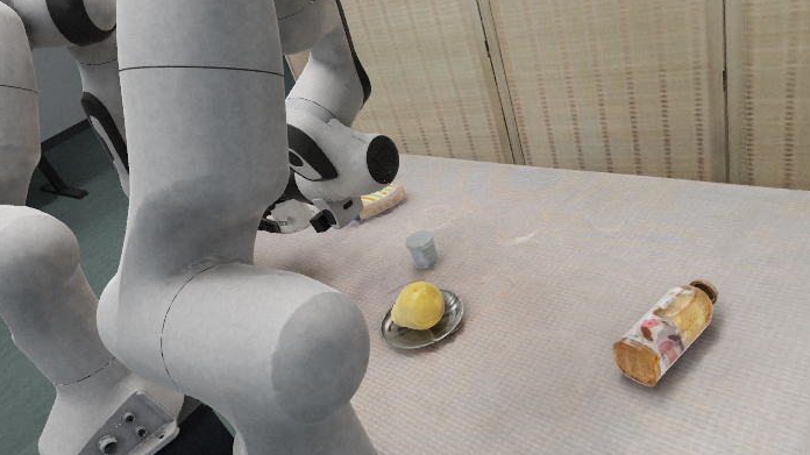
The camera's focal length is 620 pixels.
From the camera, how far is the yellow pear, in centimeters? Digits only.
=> 93.0
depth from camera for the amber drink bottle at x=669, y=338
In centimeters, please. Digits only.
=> 75.4
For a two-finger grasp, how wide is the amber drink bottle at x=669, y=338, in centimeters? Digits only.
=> 6.4
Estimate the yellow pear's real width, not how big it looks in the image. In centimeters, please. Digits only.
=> 7.8
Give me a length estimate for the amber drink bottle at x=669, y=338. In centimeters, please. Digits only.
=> 14.7
